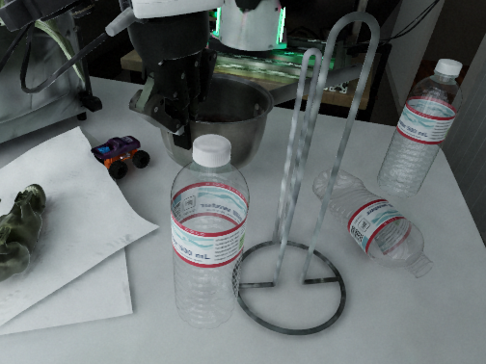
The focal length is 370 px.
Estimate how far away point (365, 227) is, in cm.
42.7
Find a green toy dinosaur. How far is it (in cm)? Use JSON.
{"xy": [11, 234], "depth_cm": 37.4}
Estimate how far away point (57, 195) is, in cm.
47.0
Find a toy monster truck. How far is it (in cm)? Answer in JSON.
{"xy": [115, 147], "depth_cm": 52.0}
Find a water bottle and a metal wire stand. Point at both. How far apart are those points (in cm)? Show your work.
Water bottle: at (206, 263), depth ≈ 29.2 cm
Metal wire stand: at (310, 122), depth ≈ 27.9 cm
Difference in the image plane ≈ 13.6 cm
Depth difference = 29.2 - 27.9 = 1.3 cm
Total distance = √(difference in the image plane² + depth difference²) = √(13.6² + 1.3²) = 13.7 cm
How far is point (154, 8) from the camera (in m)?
0.243
